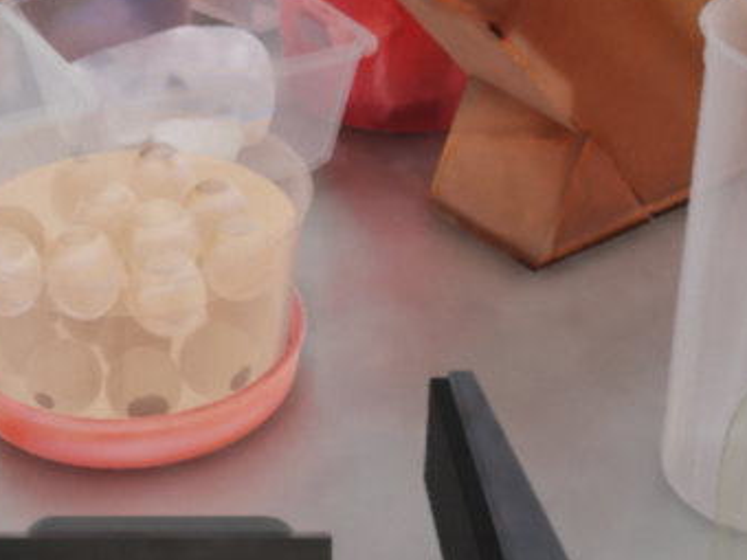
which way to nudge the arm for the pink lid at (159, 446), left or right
left

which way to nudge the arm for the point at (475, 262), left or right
right

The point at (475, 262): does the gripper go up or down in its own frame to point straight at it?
down

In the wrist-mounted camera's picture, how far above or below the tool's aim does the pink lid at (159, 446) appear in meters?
down by 0.115

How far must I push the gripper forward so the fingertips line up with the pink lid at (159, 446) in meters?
0.172

